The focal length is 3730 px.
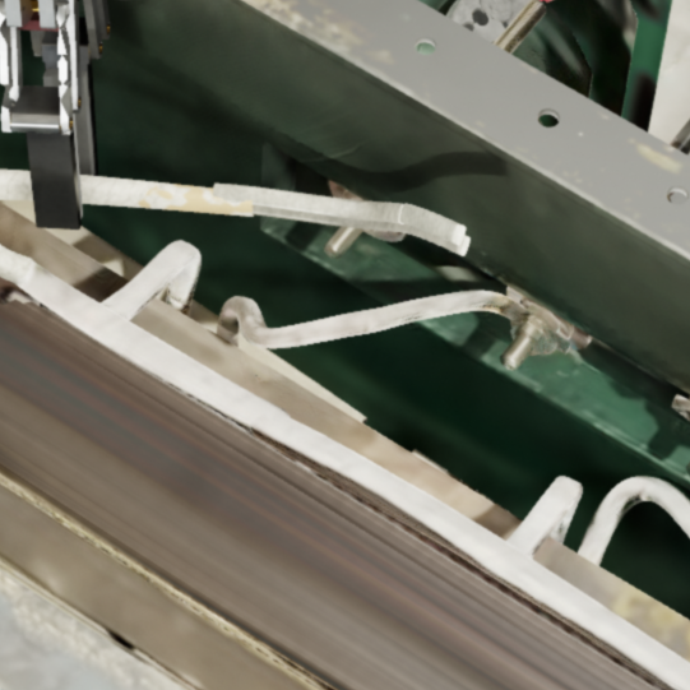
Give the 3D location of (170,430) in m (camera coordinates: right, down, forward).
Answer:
(-0.081, 0.040, 1.734)

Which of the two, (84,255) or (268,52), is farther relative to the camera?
(84,255)

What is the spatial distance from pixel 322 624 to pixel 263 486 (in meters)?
0.07

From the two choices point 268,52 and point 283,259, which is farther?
point 283,259

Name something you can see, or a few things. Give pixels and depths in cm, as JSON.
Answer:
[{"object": "red handled pliers", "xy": [477, 1], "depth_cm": 197.3}, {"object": "bent white tube", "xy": [227, 204], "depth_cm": 173.3}]

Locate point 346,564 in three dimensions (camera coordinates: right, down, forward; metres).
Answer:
(0.001, 0.100, 1.701)

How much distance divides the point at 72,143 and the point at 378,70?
0.15 m

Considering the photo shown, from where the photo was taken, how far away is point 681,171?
64.78 inches

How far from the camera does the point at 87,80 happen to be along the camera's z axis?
1738mm

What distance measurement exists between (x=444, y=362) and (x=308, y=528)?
0.509 ft

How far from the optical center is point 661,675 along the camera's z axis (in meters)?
1.67

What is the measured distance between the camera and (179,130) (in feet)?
5.97

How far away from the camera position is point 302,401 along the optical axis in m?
1.79

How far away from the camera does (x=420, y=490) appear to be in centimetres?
170.7

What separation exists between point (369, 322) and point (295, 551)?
112 mm

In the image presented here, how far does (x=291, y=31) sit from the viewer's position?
66.60 inches

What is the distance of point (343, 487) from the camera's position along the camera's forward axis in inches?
67.56
